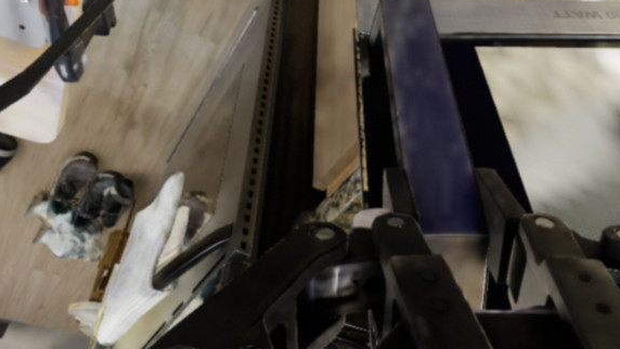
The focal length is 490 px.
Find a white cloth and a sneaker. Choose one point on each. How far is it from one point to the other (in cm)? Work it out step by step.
White cloth: pixel (153, 233), depth ~ 72.6 cm
Sneaker: pixel (104, 196), depth ~ 174.6 cm
Offset across the image ~ 57.8 cm
Depth offset = 174.6 - 72.6 = 102.0 cm
Distance = sqrt(offset across the image**2 + depth offset**2) = sqrt(57.8**2 + 102.0**2) = 117.2 cm
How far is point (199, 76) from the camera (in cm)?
145.4
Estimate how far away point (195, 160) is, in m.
0.98
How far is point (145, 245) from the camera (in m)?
0.74
